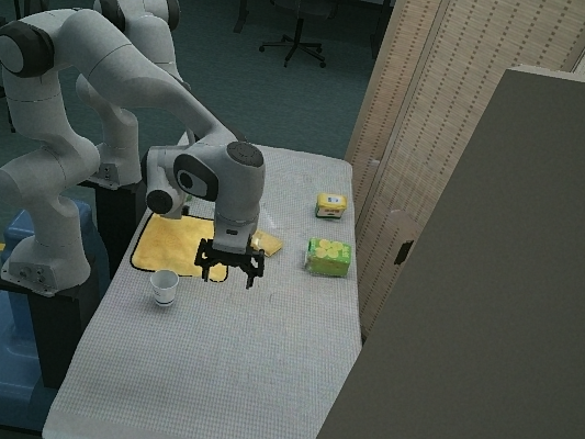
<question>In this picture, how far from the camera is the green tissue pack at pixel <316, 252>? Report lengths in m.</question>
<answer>About 1.6 m.</answer>
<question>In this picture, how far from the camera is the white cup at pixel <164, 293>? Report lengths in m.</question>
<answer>About 1.4 m.</answer>
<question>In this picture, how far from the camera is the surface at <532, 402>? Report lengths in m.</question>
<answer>About 0.8 m.</answer>
